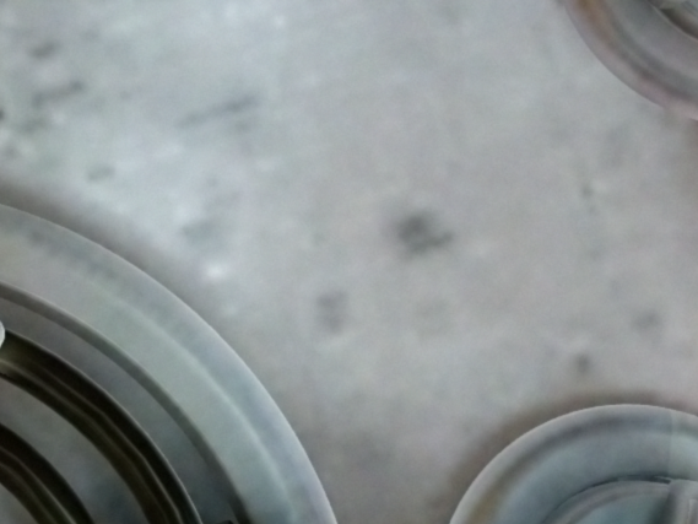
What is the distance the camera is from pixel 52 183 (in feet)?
0.73

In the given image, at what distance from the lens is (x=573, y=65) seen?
9.17 inches

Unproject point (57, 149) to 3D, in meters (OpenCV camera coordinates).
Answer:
(-0.041, -0.016, 0.223)

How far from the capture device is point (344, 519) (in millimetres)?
223

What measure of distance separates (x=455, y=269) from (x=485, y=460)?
26mm

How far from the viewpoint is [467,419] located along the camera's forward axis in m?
0.23

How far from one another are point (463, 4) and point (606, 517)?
7.3cm

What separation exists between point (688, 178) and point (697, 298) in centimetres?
1.7

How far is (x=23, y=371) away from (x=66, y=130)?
1.53 inches

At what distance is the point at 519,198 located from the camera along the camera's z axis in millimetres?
230

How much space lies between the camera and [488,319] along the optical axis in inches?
8.97

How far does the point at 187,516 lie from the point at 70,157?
0.177ft

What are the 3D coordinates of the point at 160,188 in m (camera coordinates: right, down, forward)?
(-0.026, -0.010, 0.224)

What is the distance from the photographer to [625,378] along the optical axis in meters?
0.23

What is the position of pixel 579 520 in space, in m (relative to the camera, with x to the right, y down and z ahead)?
(0.030, 0.033, 0.215)

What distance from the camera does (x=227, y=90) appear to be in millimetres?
227

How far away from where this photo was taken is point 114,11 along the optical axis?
0.23 m
